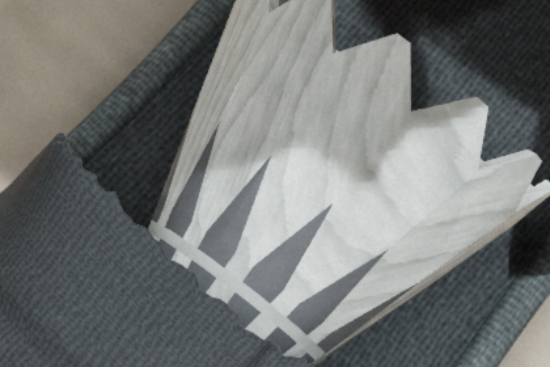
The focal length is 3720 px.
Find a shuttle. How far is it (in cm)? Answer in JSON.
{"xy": [389, 203], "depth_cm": 60.5}
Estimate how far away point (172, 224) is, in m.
0.617
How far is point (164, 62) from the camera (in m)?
0.660
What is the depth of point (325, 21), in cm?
60.3
